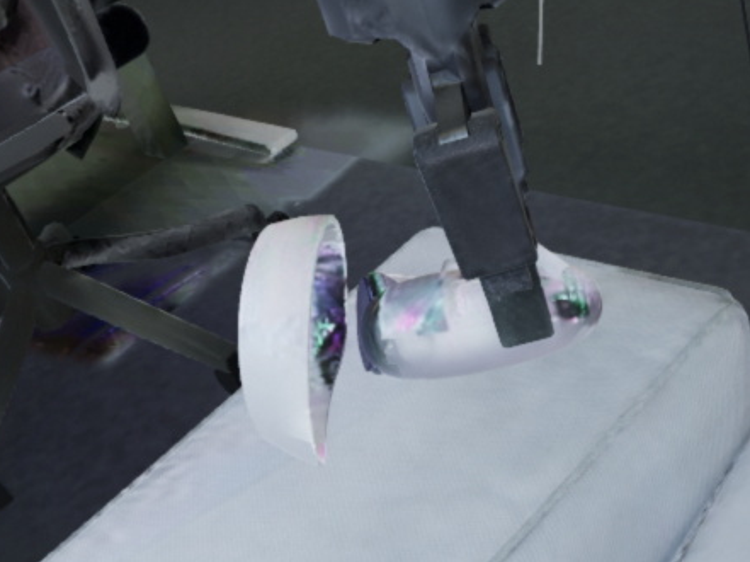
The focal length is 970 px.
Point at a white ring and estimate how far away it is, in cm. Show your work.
Pixel: (295, 397)
Edge pixels: (292, 220), (292, 454)
Size in the image = 454 - 220 = 234 px
Physical size ≈ 8.8 cm
Depth = focal length · physical size / size in the image = 970 · 8.8 / 234 = 36.5 cm
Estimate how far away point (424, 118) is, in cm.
34.1
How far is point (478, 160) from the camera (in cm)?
30.0
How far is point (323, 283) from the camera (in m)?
0.43
